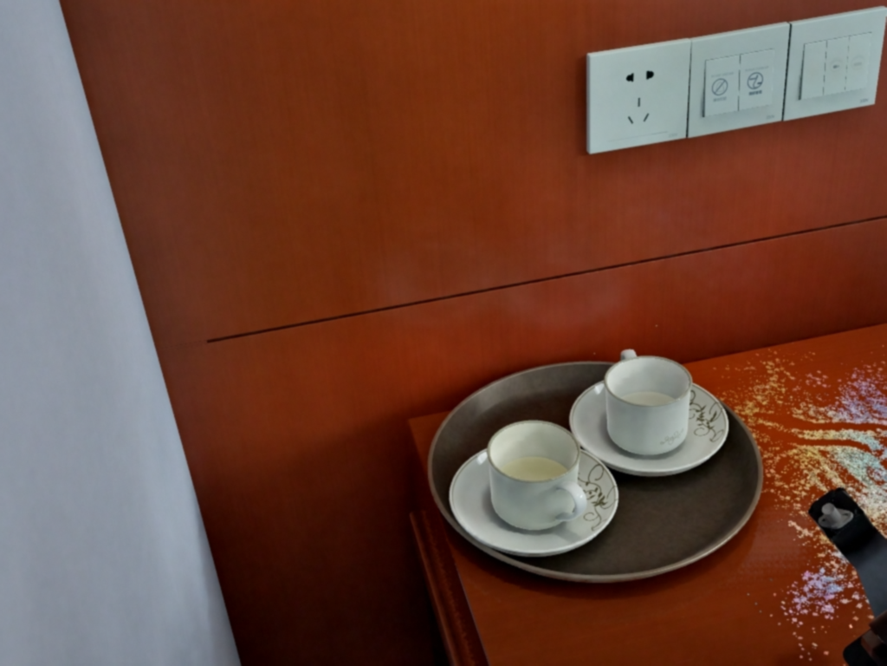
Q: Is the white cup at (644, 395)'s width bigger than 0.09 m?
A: nope
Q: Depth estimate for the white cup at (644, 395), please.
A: 0.941 m
